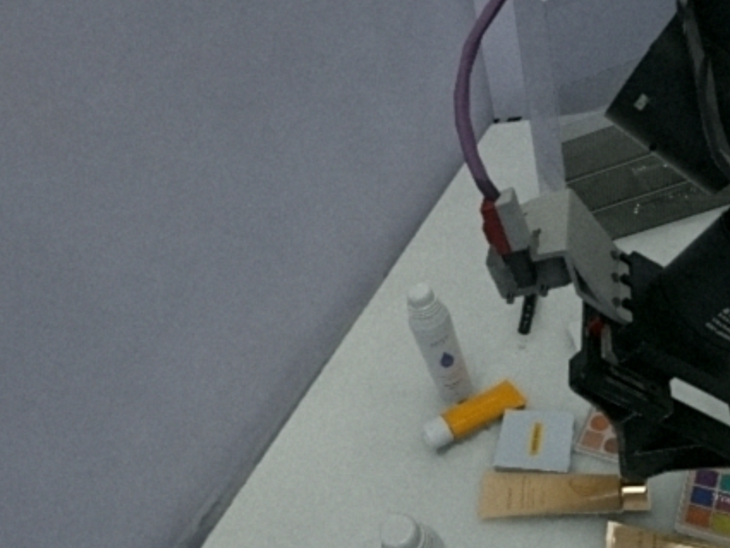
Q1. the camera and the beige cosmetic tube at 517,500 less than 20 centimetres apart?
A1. no

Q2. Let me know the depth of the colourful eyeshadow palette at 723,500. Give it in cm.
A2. 36 centimetres

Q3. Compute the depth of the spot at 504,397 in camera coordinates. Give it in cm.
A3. 53 centimetres

